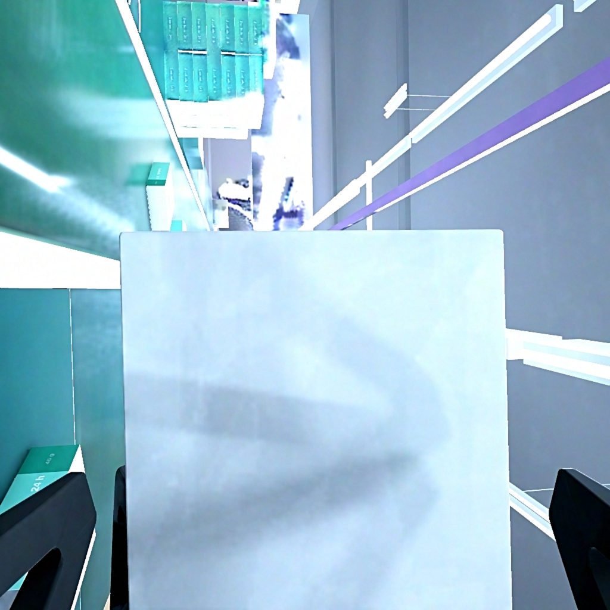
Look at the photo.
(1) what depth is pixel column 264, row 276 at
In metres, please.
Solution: 0.123 m from the camera.
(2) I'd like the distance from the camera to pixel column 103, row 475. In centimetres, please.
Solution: The depth is 60.9 cm.
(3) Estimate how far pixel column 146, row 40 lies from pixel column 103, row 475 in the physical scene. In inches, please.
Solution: I get 33.4 in.
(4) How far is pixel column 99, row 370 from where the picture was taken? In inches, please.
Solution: Roughly 23.7 in from the viewpoint.
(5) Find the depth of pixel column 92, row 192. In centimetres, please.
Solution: Roughly 60.0 cm from the viewpoint.
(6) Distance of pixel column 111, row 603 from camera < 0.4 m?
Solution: yes
